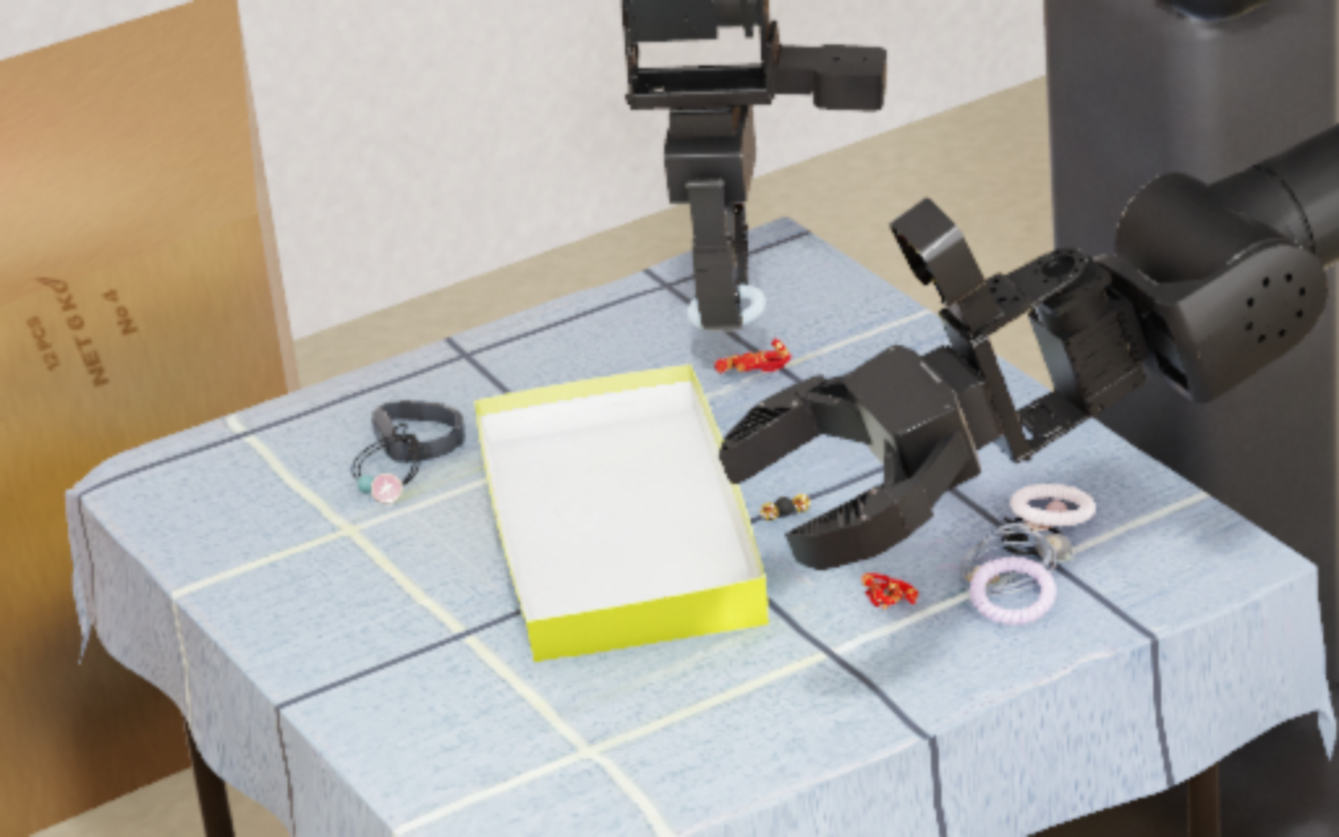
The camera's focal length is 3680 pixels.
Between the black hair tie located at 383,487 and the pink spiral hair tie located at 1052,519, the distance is 0.46 m.
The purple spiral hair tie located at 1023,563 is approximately 0.05 m in width.
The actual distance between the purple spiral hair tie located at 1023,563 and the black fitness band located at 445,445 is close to 0.44 m.
